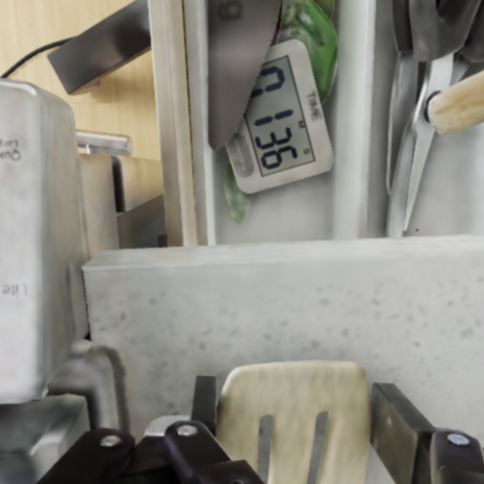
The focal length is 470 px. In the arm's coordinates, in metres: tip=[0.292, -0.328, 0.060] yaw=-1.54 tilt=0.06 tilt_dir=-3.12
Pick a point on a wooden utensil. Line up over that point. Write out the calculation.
Wooden utensil: pixel (458, 110)
Going straight down, the gripper lands at: (281, 380)
Offset right in the image ≈ 0.102 m
Offset up in the image ≈ 0.114 m
Image right, in the arm's axes = (cos(yaw), sin(yaw)) = (cos(-1.54), sin(-1.54)) = (0.031, -1.000)
Image up, in the arm's axes = (-sin(yaw), cos(yaw)) = (1.000, 0.031)
Move = offset right × image right + offset up × image up = 0.102 × (0.031, -1.000) + 0.114 × (1.000, 0.031) = (0.117, -0.098) m
Target = tip + move = (0.292, -0.328) + (0.117, -0.098) = (0.409, -0.426) m
Distance to move = √(0.117² + (-0.098)²) = 0.153 m
Already lined up (within 0.02 m)? 0.153 ≥ 0.02, so no
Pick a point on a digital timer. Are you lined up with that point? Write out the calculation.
Digital timer: pixel (278, 115)
Going straight down, the gripper lands at: (281, 380)
Offset right in the image ≈ 0.007 m
Offset up in the image ≈ 0.111 m
Image right, in the arm's axes = (cos(yaw), sin(yaw)) = (cos(-1.54), sin(-1.54)) = (0.031, -1.000)
Image up, in the arm's axes = (-sin(yaw), cos(yaw)) = (1.000, 0.031)
Move = offset right × image right + offset up × image up = 0.007 × (0.031, -1.000) + 0.111 × (1.000, 0.031) = (0.111, -0.004) m
Target = tip + move = (0.292, -0.328) + (0.111, -0.004) = (0.403, -0.332) m
Distance to move = √(0.111² + (-0.004)²) = 0.111 m
Lined up (within 0.02 m)? 0.111 ≥ 0.02, so no
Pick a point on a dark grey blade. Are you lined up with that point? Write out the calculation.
Dark grey blade: pixel (251, 14)
Going straight down, the gripper lands at: (281, 380)
Offset right in the image ≈ -0.012 m
Offset up in the image ≈ 0.165 m
Image right, in the arm's axes = (cos(yaw), sin(yaw)) = (cos(-1.54), sin(-1.54)) = (0.031, -1.000)
Image up, in the arm's axes = (-sin(yaw), cos(yaw)) = (1.000, 0.031)
Move = offset right × image right + offset up × image up = -0.012 × (0.031, -1.000) + 0.165 × (1.000, 0.031) = (0.165, 0.017) m
Target = tip + move = (0.292, -0.328) + (0.165, 0.017) = (0.457, -0.311) m
Distance to move = √(0.165² + 0.017²) = 0.166 m
Lined up (within 0.02 m)? 0.166 ≥ 0.02, so no
